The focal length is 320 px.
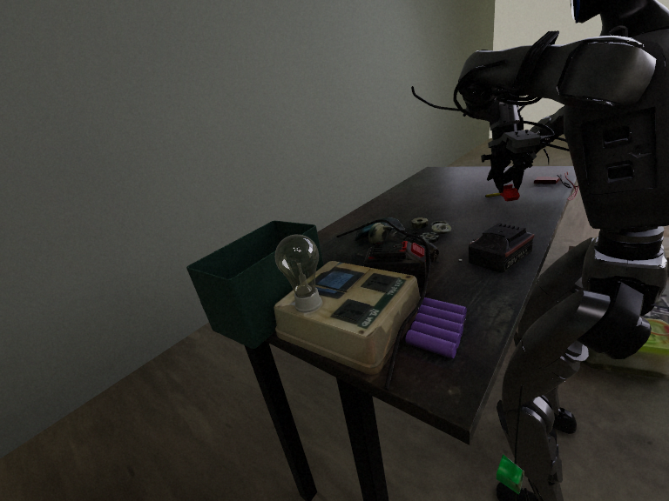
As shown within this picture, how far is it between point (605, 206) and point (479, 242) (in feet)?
0.652

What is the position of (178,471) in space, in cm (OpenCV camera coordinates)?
(-54.4, 77.2, 110.8)

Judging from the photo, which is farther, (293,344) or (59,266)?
(59,266)

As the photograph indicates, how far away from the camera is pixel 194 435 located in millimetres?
1227

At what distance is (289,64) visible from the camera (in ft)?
6.746

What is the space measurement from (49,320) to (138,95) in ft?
3.440

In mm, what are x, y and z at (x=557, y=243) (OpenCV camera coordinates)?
(1442, -48, 2061)

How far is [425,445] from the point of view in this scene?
3.445ft

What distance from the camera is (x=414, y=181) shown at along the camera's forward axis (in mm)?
1171

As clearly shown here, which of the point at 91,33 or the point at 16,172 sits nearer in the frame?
the point at 16,172

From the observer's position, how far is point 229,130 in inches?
71.21

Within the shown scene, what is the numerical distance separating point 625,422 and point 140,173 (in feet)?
6.927

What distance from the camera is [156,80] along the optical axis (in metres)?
1.487

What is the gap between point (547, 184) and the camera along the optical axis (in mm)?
913

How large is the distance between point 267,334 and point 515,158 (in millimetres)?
641

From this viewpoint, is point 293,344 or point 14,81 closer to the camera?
point 293,344

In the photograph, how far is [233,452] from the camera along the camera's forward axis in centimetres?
113.7

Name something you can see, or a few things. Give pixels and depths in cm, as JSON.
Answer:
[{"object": "dark cable", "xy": [413, 313], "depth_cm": 45.7}, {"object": "clear light bulb", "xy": [297, 248], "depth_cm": 40.9}, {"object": "cream test box", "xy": [349, 313], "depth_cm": 43.2}]
